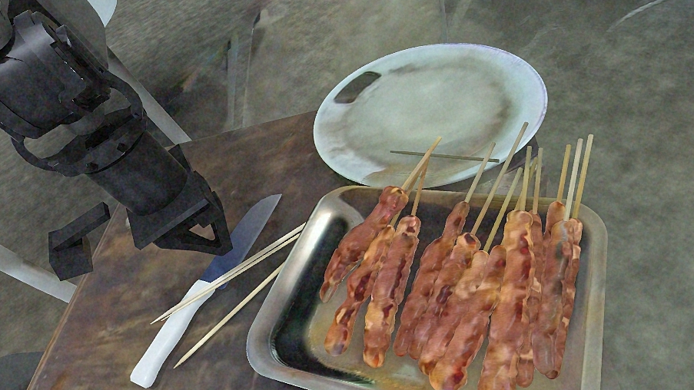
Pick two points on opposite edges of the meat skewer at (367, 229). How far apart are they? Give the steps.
Real span: about 19.7 cm
Opposite edges: (321, 287), (441, 137)
Apparent span = sqrt((441 - 321)^2 + (287 - 137)^2) = 192 px
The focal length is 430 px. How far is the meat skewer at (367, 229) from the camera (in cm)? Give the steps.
Distance = focal length * real span / apparent span = 430 * 19.7 / 192 = 44.1 cm
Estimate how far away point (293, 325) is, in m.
0.431
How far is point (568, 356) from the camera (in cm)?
33.9
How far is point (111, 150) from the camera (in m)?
0.314
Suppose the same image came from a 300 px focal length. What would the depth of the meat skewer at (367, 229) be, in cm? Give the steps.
Distance = focal length * real span / apparent span = 300 * 19.7 / 192 = 30.8 cm
